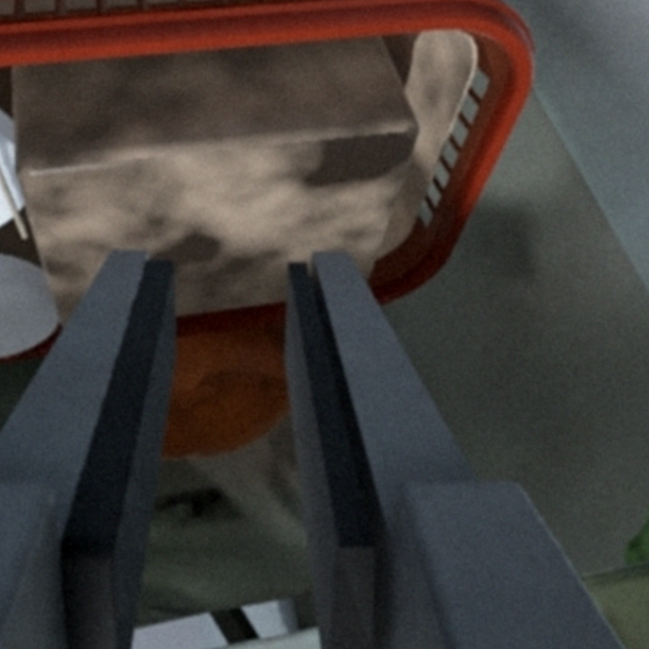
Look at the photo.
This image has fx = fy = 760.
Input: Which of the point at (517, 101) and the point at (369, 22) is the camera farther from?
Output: The point at (517, 101).
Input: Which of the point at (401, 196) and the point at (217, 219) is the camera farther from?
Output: The point at (401, 196).
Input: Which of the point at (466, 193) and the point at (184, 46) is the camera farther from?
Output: The point at (466, 193).
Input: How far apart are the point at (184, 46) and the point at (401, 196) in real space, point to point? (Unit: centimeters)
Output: 13.6 centimeters.
